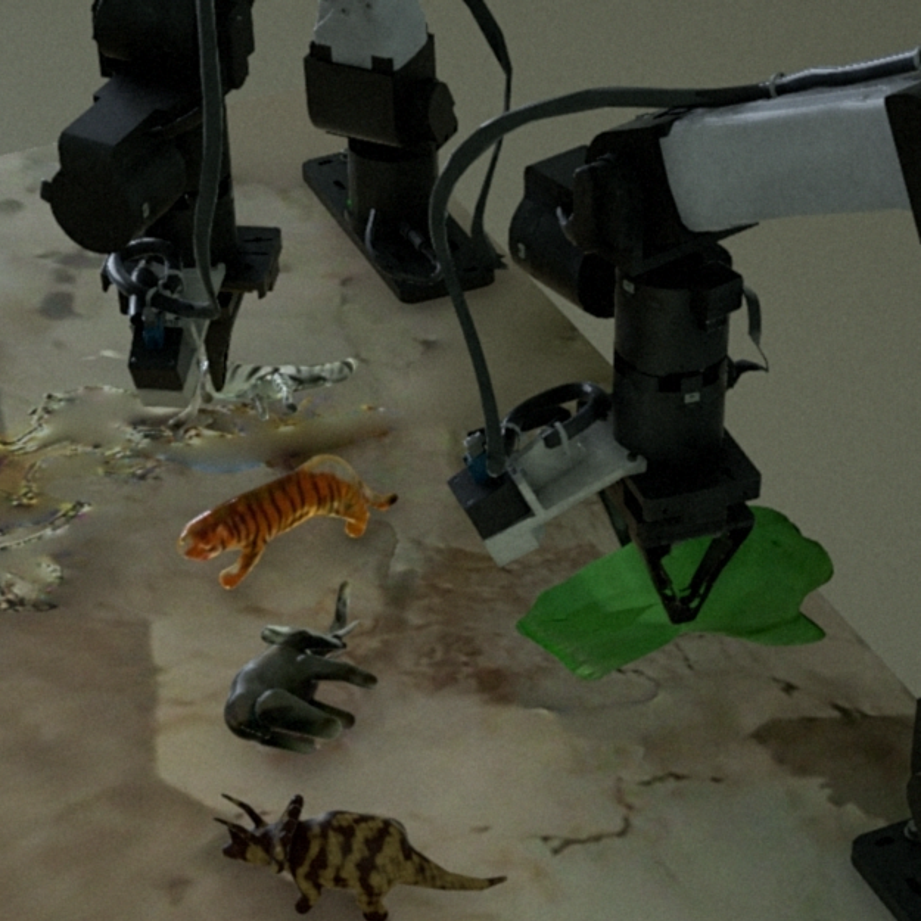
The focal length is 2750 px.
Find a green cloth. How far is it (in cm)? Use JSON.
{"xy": [759, 579], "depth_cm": 143.9}
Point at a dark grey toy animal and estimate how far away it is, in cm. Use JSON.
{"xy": [274, 708], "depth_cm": 144.6}
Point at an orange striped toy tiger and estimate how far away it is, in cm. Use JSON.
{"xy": [333, 487], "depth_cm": 160.4}
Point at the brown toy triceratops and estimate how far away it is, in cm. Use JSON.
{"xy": [311, 846], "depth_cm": 136.0}
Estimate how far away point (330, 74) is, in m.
1.801
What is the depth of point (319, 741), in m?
1.465
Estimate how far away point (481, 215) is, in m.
1.822
